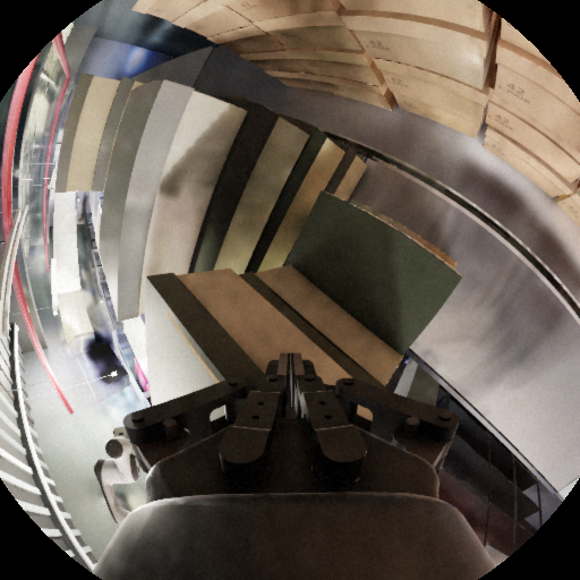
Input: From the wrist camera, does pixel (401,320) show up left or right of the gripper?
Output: right
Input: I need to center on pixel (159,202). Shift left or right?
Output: left
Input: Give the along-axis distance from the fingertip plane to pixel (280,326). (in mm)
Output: 79mm
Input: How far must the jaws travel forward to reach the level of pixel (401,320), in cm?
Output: 14.1cm
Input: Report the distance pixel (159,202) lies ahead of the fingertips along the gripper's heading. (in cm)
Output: 11.2cm
